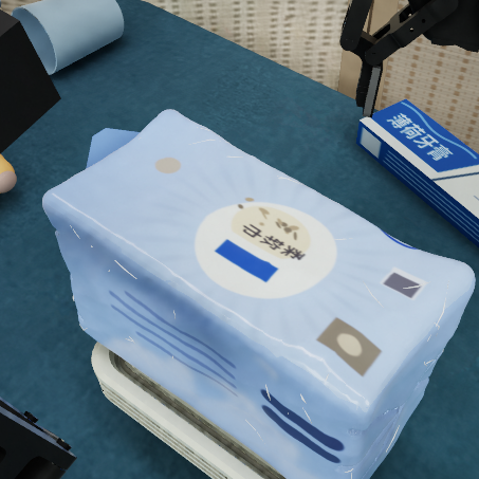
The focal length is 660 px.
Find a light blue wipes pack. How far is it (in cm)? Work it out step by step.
Location: (245, 288)
Edge pixels: (42, 199), (421, 399)
Apparent span = √((421 − 42)² + (399 − 199)²) = 429 px
Real span ≈ 21.0 cm
Depth = focal length × real span / apparent span = 660 × 21.0 / 429 = 32.3 cm
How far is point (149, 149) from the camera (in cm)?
35.4
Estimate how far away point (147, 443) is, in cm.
45.8
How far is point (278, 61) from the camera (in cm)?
94.4
